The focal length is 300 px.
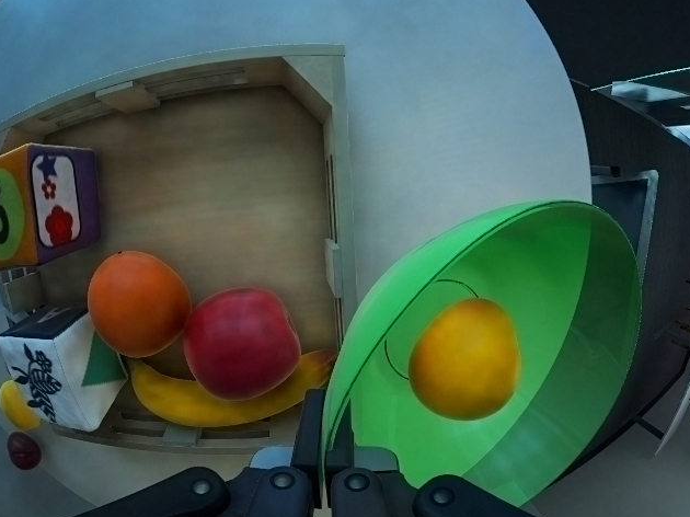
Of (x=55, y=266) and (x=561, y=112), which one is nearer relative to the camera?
(x=55, y=266)

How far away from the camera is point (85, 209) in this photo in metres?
0.164

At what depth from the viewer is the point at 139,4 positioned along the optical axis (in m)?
0.159

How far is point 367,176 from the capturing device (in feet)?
0.740

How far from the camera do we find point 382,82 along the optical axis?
213mm

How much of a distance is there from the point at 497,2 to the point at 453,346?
340 mm

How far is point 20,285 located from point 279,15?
316 millimetres

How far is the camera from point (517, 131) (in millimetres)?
240

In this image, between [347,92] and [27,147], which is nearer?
[27,147]

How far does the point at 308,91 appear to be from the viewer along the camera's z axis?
0.169m

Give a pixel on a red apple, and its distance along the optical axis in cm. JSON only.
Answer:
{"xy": [225, 347], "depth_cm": 15.7}

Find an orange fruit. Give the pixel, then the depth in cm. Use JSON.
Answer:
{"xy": [161, 306], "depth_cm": 15.7}

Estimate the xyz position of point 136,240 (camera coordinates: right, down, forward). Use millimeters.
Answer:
(-161, -14, 197)

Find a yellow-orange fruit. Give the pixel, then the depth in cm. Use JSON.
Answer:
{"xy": [471, 379], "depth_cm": 11.0}

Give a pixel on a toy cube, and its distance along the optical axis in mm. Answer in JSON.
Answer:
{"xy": [71, 367], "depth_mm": 137}

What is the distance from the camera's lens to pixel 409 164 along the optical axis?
0.229 metres

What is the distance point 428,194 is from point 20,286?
1.192 ft

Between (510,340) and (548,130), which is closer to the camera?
(510,340)

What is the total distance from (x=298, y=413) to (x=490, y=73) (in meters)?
0.352

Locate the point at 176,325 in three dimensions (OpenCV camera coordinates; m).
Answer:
(-0.107, 0.043, 0.171)

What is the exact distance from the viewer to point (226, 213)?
0.207 meters
